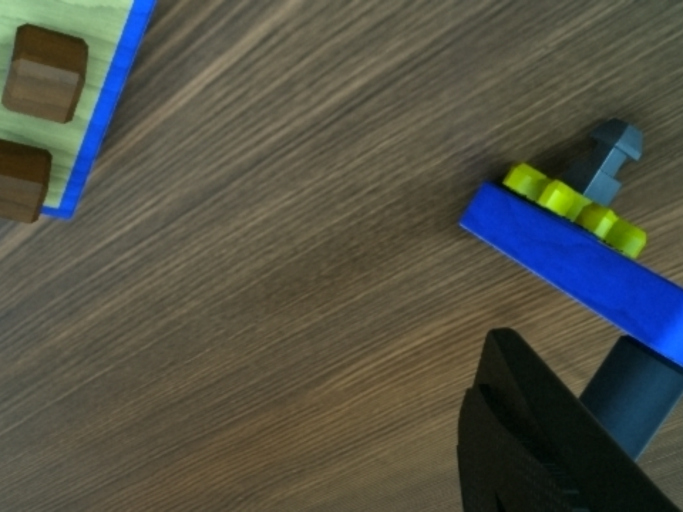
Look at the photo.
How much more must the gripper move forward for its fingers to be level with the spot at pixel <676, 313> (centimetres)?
Approximately 4.7 cm.
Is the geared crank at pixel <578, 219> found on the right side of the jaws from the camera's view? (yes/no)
yes
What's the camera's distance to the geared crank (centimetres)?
The depth is 21.0 cm.
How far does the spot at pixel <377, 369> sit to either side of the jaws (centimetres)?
4.7 cm to the right to line up with the spot at pixel <377, 369>.
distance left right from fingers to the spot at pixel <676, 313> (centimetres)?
Approximately 8.7 cm to the right.
